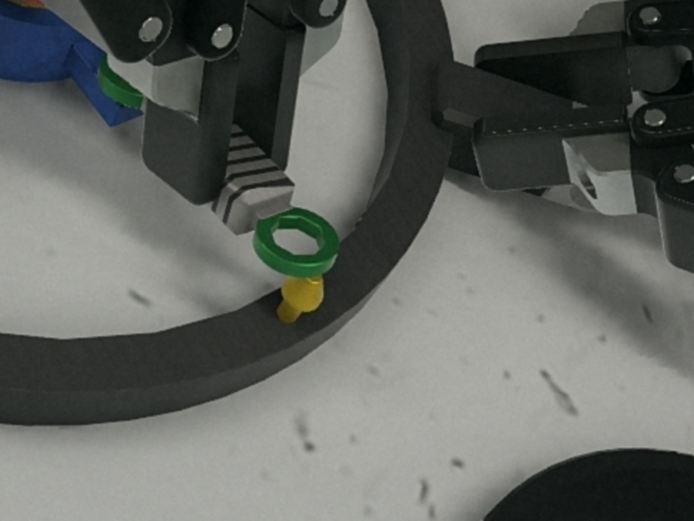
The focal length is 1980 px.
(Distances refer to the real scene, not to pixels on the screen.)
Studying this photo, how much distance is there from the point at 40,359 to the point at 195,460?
0.041m

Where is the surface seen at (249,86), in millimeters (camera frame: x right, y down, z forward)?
(-21, -37, 426)

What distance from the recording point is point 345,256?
17.55 inches

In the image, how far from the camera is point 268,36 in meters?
0.416

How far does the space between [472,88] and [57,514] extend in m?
0.153

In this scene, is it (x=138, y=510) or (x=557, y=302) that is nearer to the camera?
(x=138, y=510)

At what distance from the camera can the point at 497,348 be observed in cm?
46.8

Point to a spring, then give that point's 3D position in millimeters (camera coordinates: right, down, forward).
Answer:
(245, 192), at (-21, -14, 418)

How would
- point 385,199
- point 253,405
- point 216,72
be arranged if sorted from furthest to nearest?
point 385,199 > point 253,405 > point 216,72

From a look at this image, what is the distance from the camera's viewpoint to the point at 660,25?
18.88 inches

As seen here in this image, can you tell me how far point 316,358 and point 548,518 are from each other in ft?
0.209

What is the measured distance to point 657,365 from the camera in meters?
0.486

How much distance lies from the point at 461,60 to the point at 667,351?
94mm

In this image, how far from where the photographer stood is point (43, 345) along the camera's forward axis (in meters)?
0.402

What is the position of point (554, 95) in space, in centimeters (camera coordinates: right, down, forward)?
(5.2, -4.1, 49.4)

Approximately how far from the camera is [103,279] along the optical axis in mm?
435

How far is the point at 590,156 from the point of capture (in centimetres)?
46.6
